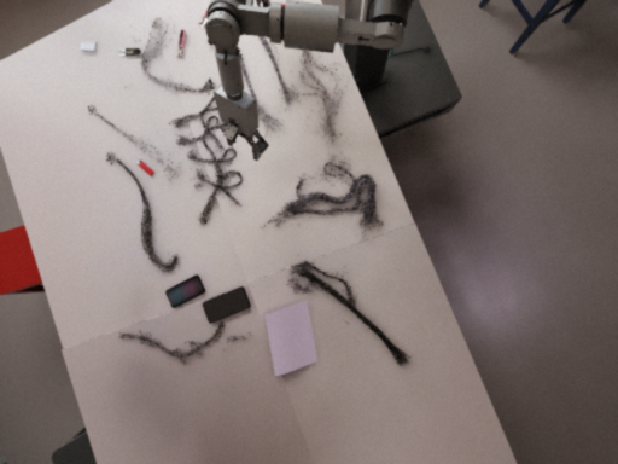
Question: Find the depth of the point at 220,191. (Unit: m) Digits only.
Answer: 1.01

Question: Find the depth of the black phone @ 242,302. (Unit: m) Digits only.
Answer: 0.98

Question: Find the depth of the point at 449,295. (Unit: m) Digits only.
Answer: 1.61

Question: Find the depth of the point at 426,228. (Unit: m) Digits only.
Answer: 1.64

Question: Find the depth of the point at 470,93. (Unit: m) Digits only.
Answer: 1.65

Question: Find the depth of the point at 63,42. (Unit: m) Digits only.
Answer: 1.11

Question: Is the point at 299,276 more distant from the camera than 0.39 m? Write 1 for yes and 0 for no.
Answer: 1

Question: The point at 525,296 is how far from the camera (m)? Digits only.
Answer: 1.57

